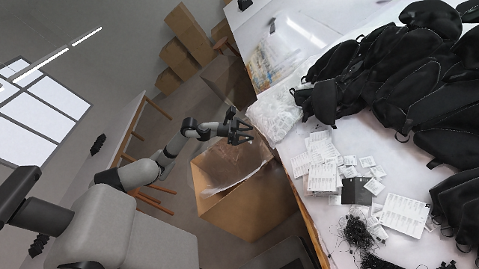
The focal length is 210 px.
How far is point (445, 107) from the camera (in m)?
0.561
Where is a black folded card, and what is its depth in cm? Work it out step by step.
Pixel: (357, 191)
Edges: (356, 177), (356, 204)
Span in the image = 204 - 177 = 27 px
Real span: about 8.7 cm
Depth = focal length * real span / span in the image = 210 * 8.7 / 27 = 67.7 cm
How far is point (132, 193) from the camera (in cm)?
211.4
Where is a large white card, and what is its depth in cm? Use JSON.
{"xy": [410, 219], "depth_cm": 53.9}
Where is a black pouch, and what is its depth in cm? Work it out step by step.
Pixel: (325, 104)
Edges: (322, 123), (328, 79)
Span in the image = sqrt((328 - 322)^2 + (123 - 79)^2) = 44 px
Real span: about 18.5 cm
Depth = focal length * real span / span in the image = 210 * 18.5 / 44 = 88.3 cm
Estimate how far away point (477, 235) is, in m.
0.439
